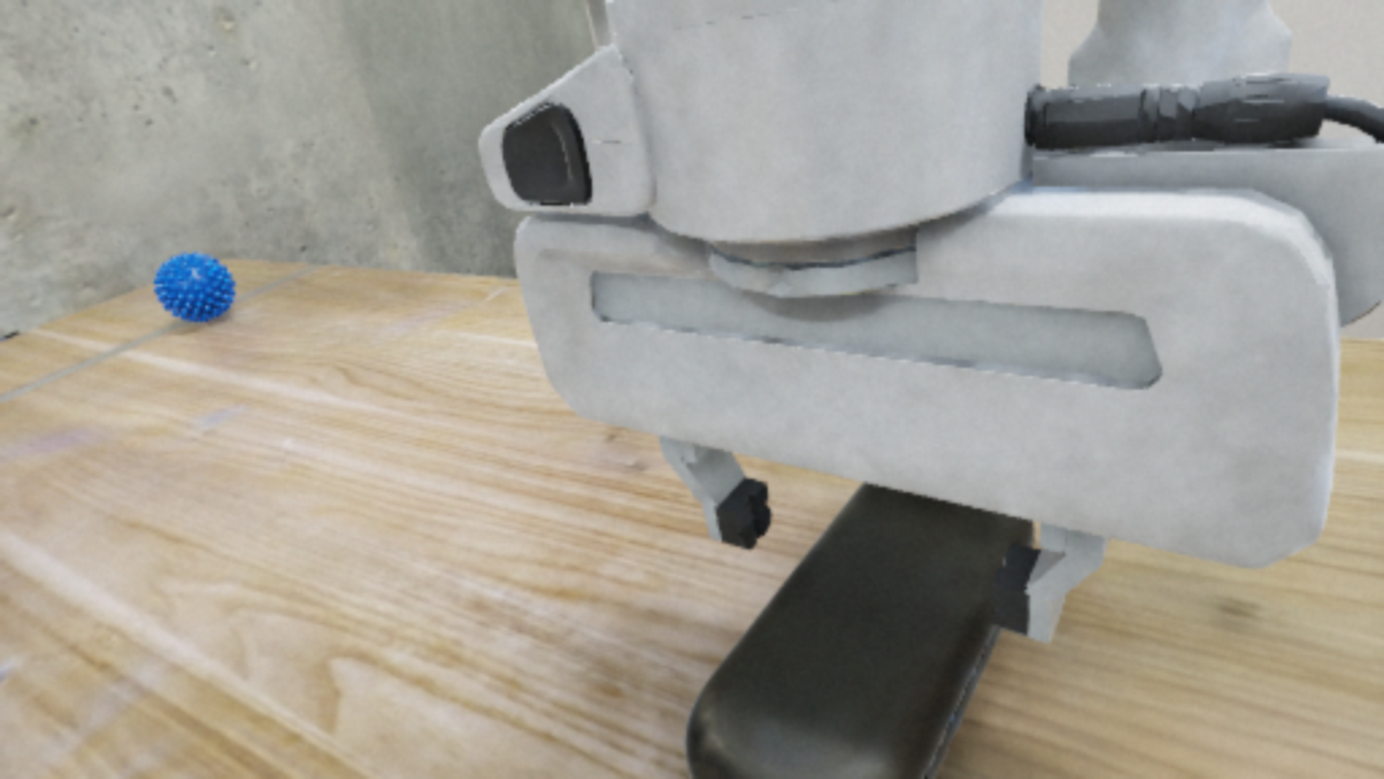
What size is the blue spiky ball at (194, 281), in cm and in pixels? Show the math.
True size ≈ 6.5 cm
Edges: (194, 252), (194, 321)
Apparent size = 321 - 252 = 69 px
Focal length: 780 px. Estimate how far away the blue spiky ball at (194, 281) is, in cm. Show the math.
Distance = focal length * true size / apparent size = 780 * 6.5 / 69 = 73.5 cm
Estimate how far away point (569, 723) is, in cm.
25.9
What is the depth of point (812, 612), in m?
0.236
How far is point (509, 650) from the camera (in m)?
0.293
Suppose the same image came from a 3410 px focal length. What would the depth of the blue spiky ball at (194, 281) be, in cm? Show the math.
Distance = focal length * true size / apparent size = 3410 * 6.5 / 69 = 321.2 cm
